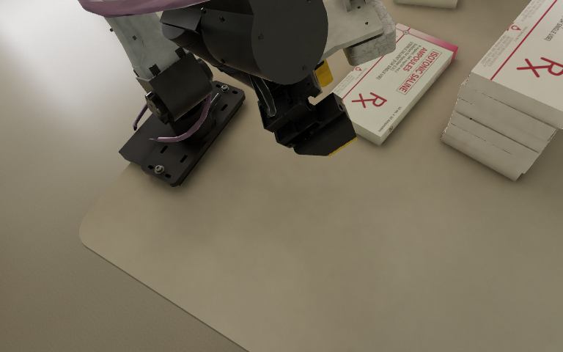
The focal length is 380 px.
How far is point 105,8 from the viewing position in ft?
0.52

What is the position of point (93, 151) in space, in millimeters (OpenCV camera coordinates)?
(-803, -105, 1613)

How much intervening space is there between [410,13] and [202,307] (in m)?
0.62

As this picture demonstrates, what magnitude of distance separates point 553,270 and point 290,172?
350 mm

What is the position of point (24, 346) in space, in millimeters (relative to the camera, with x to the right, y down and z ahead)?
(-837, 555, 1229)

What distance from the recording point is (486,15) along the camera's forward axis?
2.225 feet

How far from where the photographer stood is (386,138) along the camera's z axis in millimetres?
573

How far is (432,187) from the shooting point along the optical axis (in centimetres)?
52.3

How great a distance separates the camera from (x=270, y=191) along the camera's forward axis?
1.814ft

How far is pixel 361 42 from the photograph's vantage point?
30.0 centimetres

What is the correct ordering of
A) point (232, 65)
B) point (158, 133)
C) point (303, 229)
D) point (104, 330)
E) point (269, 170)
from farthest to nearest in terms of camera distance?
point (104, 330), point (158, 133), point (269, 170), point (303, 229), point (232, 65)

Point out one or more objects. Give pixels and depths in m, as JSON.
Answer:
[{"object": "medicine box", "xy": [469, 140], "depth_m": 0.515}]

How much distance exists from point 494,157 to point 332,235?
0.24 meters

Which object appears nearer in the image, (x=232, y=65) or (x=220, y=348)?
(x=232, y=65)

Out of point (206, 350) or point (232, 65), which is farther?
point (206, 350)

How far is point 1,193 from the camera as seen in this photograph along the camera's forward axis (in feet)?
5.13

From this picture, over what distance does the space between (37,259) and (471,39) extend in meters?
1.53

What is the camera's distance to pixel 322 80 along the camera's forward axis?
42.2 cm
